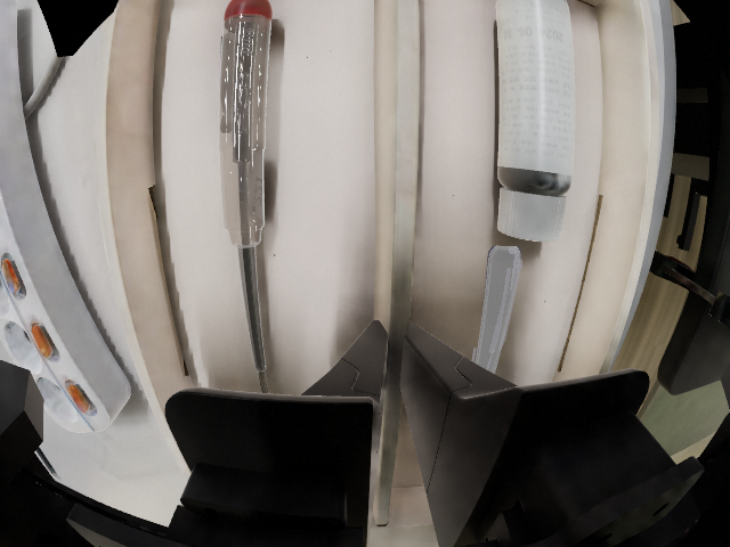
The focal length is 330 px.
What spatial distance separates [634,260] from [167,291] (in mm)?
171

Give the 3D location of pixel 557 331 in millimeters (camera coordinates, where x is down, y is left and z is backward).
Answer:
(25, -83, -123)

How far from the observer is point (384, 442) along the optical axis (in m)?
0.109

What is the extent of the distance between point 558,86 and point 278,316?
11.8cm

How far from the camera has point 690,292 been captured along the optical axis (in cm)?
17.9

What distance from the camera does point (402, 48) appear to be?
0.067m

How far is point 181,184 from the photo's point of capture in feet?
0.325

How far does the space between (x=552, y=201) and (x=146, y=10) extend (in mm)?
145

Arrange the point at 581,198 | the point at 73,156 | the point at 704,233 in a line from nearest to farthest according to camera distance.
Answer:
the point at 581,198 < the point at 73,156 < the point at 704,233

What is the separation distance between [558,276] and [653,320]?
1550 mm

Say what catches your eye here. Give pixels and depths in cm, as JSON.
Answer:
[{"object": "small bottle", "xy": [533, 143], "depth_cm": 7.6}, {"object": "clear plastic spoon", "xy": [505, 279], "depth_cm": 10.7}]

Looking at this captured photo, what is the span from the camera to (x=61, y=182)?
0.130 meters

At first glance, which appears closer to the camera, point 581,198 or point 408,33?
point 408,33

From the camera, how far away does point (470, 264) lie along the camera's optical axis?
112 millimetres

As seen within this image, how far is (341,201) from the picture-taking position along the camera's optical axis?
103 mm

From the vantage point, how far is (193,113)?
0.091 meters

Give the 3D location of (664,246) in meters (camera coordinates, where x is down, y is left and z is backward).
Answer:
(-0.109, -1.218, -0.941)

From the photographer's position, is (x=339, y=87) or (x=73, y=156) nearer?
(x=339, y=87)
